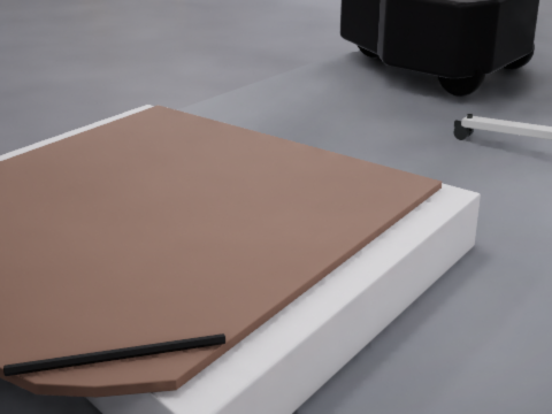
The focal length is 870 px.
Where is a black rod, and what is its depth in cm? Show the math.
Position in the image: (39, 367)
Opposite edges: (3, 370), (225, 338)
Size in pixels = √((225 − 3)² + (370 − 338)²) = 224 px
True size ≈ 28.2 cm
Depth = focal length × true size / size in pixels = 870 × 28.2 / 224 = 109.5 cm
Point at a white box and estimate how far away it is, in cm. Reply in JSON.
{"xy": [354, 290], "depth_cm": 138.2}
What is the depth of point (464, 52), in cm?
261.2
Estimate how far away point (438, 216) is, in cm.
164.3
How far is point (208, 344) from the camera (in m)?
1.180
